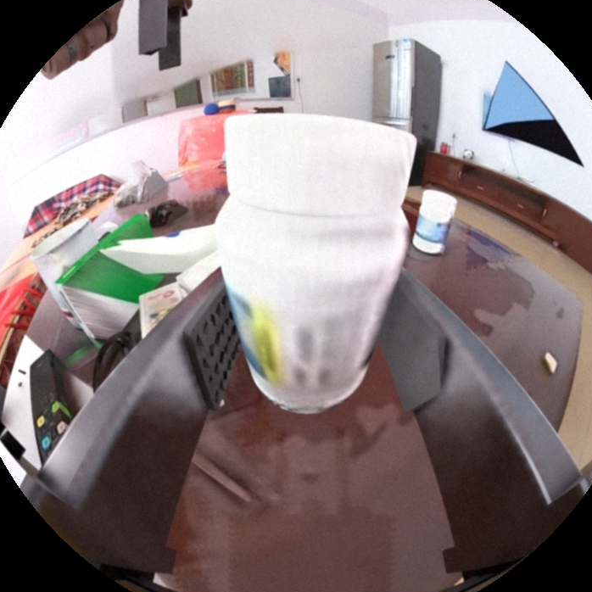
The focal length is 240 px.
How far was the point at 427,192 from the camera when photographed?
9.66 inches

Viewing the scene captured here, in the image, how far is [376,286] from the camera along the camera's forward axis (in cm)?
4.2

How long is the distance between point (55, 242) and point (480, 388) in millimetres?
352

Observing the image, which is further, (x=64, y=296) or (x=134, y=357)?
(x=64, y=296)

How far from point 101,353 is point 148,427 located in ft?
0.663

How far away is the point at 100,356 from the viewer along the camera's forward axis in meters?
0.156

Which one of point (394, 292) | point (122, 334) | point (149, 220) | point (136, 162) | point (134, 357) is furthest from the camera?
point (136, 162)

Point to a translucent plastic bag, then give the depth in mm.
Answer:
(134, 192), 562 mm

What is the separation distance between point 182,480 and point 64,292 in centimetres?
18.5

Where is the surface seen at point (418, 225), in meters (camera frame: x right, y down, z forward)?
(0.156, -0.090, 0.267)

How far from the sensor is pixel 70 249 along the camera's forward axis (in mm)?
150

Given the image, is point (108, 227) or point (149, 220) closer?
point (108, 227)

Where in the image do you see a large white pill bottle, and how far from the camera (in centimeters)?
(283, 308), 4.2 centimeters

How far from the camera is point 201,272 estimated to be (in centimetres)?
18.3

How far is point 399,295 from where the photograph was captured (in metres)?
0.061

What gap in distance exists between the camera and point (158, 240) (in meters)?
0.185

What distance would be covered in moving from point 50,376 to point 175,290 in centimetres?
15.7

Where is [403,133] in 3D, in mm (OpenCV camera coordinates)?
(17, -26, 30)

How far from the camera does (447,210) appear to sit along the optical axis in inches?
9.00
